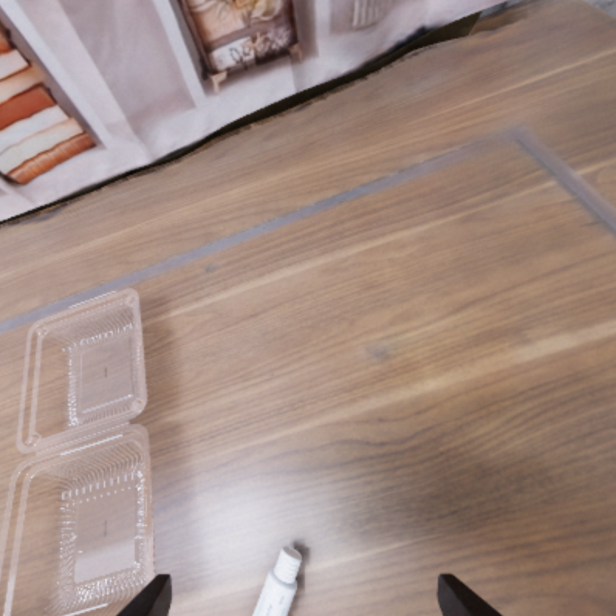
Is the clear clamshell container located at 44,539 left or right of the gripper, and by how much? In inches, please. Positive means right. -8.9
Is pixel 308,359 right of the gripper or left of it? right
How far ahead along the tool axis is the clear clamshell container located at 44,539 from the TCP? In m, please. 0.158
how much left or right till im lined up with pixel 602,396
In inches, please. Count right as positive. 10.2
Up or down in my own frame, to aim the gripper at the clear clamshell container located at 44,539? down
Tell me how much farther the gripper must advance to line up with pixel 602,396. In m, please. 0.149
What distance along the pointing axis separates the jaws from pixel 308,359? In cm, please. 21.2
